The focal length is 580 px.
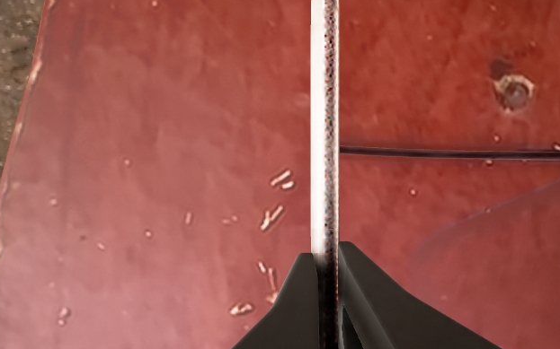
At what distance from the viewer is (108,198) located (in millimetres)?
215

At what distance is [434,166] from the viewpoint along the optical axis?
0.753 ft

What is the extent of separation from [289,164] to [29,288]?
4.17 inches

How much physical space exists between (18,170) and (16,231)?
2.2cm

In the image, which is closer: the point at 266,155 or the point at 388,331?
the point at 388,331

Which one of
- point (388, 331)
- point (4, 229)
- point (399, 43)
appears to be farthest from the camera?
point (399, 43)

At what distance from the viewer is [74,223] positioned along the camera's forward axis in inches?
8.38

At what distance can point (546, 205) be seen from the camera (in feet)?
0.77

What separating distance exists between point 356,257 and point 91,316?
5.35 inches

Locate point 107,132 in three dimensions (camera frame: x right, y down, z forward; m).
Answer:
(-0.065, -0.016, 0.216)

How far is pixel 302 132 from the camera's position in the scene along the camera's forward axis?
0.23 m

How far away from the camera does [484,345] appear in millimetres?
72

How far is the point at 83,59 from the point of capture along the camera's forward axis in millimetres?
217

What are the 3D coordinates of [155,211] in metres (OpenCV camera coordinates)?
(-0.046, 0.014, 0.216)

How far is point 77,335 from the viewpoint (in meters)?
0.21

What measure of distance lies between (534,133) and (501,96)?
0.067 ft

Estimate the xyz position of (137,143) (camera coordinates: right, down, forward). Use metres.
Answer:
(-0.054, -0.012, 0.217)

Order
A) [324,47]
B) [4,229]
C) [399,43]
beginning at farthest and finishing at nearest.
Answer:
[399,43], [4,229], [324,47]

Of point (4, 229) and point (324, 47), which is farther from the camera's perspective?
point (4, 229)

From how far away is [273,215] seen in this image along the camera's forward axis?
221 mm

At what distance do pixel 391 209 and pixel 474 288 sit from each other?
4.6 cm

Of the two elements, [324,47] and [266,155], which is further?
[266,155]

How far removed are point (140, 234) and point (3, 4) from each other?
82.6cm
